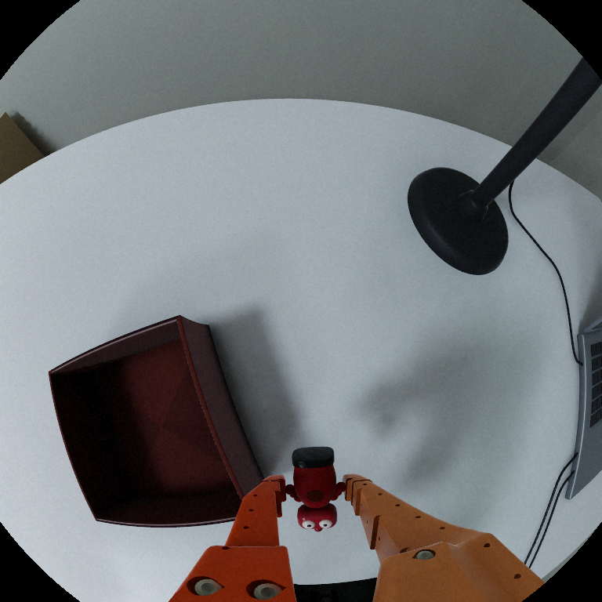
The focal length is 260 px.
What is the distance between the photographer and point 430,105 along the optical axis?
484 mm

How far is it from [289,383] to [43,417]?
0.256 m

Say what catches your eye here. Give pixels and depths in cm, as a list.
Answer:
- red minifigure [317,471]: 8.3 cm
- dark red box [125,456]: 14.3 cm

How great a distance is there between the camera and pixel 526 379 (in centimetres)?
16.9

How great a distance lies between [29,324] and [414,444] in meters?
0.385

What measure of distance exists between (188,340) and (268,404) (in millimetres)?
73

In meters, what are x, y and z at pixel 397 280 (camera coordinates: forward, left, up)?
(0.188, -0.074, 0.016)

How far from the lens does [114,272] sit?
0.598ft

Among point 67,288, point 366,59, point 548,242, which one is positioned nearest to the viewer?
point 67,288

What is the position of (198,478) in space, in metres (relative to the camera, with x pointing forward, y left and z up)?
(0.144, 0.073, -0.127)

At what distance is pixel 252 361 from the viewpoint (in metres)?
0.169

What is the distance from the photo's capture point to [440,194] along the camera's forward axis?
0.194m

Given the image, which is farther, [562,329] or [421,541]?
[562,329]

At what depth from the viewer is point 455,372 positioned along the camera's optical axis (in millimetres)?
171

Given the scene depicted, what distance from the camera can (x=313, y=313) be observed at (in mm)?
179

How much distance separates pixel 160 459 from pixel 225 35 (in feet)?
2.311

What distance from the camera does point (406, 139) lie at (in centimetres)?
23.2

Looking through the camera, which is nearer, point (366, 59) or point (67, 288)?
point (67, 288)
